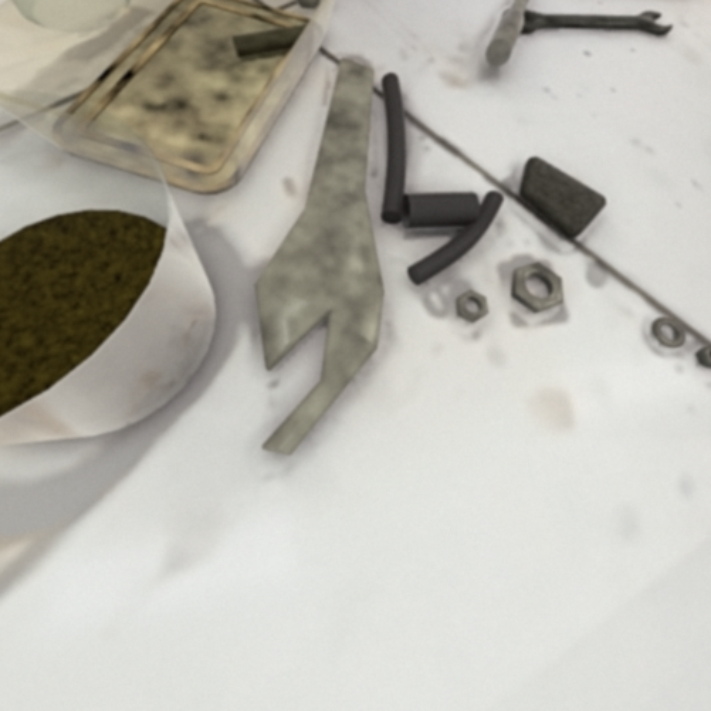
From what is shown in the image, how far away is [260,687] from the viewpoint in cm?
11.2

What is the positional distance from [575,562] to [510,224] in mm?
133

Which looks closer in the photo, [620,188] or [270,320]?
[270,320]

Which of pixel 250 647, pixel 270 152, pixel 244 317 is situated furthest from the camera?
pixel 270 152

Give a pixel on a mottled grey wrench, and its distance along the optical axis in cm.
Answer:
(331, 233), 13.9 cm

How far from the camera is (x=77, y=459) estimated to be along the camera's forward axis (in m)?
0.122

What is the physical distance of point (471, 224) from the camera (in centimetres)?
14.3

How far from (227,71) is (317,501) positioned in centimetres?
21.1

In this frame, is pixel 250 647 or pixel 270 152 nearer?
pixel 250 647

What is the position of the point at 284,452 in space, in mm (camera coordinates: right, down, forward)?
(-22, 28, 118)

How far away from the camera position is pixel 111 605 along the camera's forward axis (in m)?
0.114

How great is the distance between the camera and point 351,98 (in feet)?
0.523

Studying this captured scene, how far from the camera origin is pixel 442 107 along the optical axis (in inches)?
6.76

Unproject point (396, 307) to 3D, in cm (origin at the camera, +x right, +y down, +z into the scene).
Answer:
(1.7, -2.3, 14.1)

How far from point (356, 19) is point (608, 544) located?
0.962 ft

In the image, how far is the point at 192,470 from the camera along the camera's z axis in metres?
0.123

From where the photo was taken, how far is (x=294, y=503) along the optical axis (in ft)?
0.403

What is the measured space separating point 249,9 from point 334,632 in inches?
11.83
